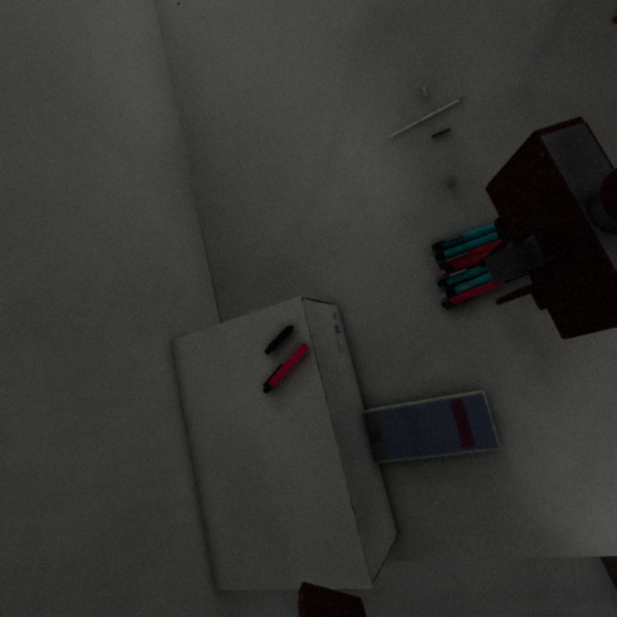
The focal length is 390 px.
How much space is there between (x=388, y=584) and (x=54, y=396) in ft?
2.188

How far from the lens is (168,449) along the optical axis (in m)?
0.494

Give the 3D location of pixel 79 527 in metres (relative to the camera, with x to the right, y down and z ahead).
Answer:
(-0.221, 0.212, 0.375)

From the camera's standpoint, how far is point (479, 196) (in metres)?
0.507

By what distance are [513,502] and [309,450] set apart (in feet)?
0.841

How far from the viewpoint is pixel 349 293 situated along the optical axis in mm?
575

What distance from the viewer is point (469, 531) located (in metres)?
0.488

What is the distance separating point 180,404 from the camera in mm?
535

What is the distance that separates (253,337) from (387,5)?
52.9 centimetres

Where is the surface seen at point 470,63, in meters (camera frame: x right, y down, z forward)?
(0.218, -0.329, 0.522)

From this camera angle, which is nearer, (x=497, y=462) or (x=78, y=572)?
(x=78, y=572)

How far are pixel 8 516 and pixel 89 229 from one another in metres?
0.317

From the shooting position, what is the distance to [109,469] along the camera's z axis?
1.374 ft

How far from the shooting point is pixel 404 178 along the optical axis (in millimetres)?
551

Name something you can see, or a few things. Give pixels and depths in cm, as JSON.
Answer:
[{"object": "pink pen barrel", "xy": [276, 379], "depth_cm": 46.6}, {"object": "turquoise pen", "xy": [441, 243], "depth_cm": 51.1}, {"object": "white box", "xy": [262, 469], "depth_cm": 47.7}, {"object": "flat rectangular box", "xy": [408, 441], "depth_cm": 50.5}]

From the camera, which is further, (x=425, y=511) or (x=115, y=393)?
(x=425, y=511)

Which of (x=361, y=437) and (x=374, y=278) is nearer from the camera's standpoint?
(x=361, y=437)

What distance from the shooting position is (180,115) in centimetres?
74.0
